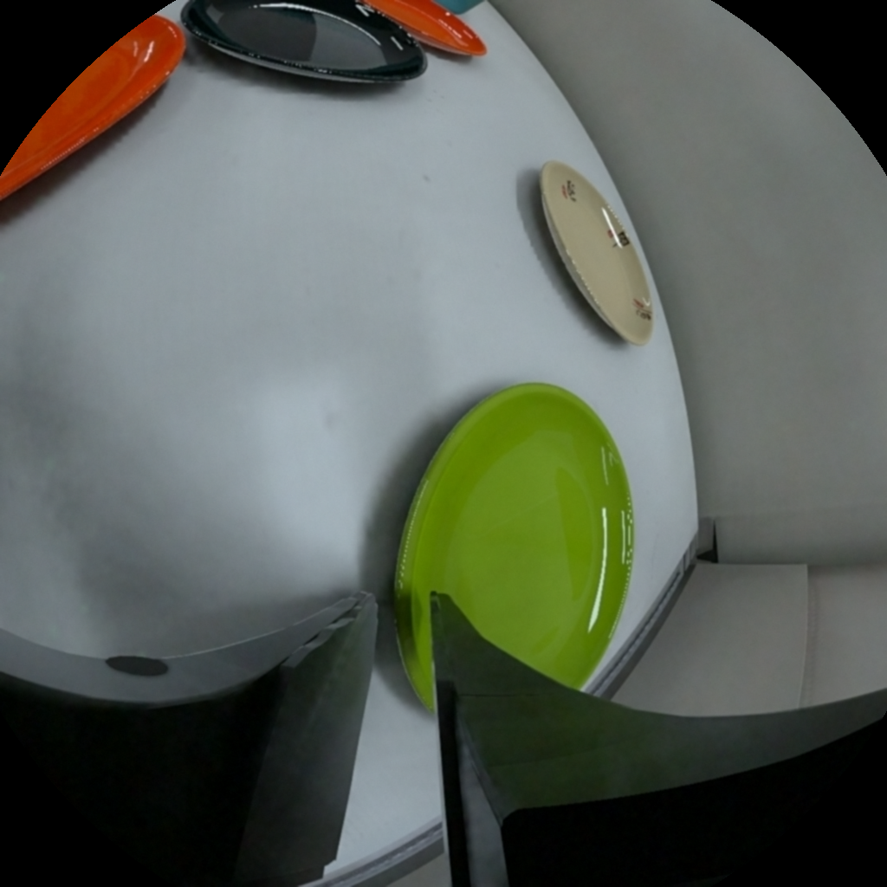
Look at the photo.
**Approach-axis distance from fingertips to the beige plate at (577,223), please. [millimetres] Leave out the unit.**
200

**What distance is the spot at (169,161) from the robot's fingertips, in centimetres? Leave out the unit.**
15.9

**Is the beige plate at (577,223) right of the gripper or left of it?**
right

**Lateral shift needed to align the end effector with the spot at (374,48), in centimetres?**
3.2 left

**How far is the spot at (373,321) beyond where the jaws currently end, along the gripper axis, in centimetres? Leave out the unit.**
5.8

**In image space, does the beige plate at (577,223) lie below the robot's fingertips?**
no

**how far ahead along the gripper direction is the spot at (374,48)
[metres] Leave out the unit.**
0.157

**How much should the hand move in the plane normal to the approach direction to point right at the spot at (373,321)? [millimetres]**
13 left, 57 up

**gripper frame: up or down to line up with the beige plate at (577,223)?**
up

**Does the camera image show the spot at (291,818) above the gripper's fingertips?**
no

